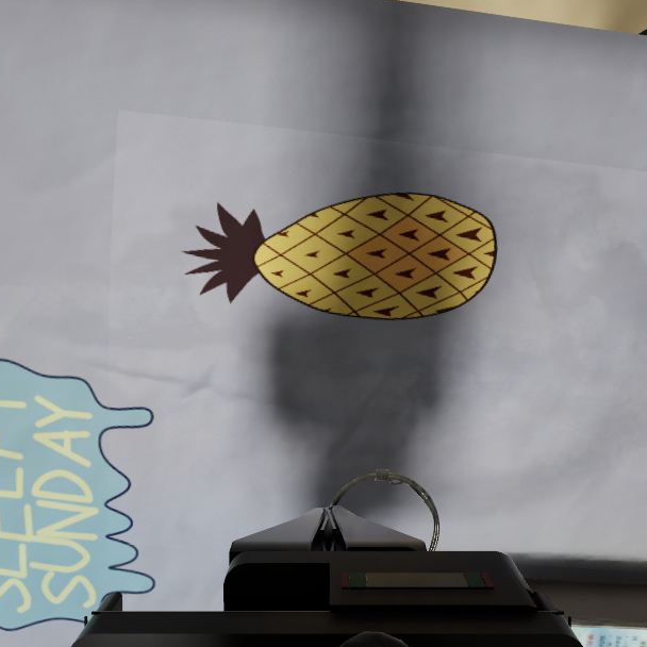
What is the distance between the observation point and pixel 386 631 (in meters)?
0.097

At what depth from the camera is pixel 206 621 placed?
10.0 centimetres

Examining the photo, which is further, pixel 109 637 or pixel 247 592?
pixel 247 592

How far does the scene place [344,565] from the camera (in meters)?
0.116

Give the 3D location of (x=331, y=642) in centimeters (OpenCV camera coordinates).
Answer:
(0.2, 6.2, 9.7)

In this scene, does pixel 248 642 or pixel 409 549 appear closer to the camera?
pixel 248 642

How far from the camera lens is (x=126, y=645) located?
3.85 inches

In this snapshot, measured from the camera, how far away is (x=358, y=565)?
4.56 inches

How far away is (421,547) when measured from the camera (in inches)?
4.90

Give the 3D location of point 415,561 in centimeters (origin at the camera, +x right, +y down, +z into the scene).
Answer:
(2.2, 5.6, 11.7)

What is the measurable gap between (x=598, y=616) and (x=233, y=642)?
0.841 ft

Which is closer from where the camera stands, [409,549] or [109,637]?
[109,637]

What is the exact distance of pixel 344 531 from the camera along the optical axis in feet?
0.457

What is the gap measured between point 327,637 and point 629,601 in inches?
10.73

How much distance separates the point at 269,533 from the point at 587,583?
25.7cm

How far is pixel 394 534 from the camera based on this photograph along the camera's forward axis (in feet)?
0.442
